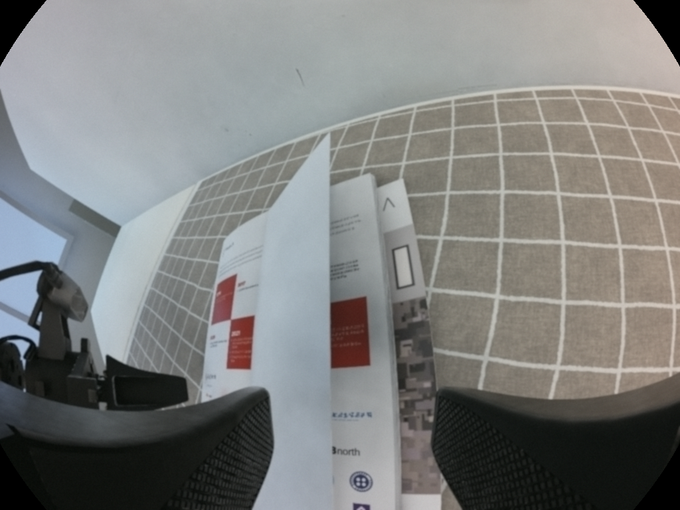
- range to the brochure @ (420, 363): 15.1 cm.
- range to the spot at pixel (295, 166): 32.8 cm.
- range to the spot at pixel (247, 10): 18.1 cm.
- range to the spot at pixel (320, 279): 13.9 cm.
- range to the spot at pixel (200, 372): 26.4 cm.
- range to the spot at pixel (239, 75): 26.8 cm.
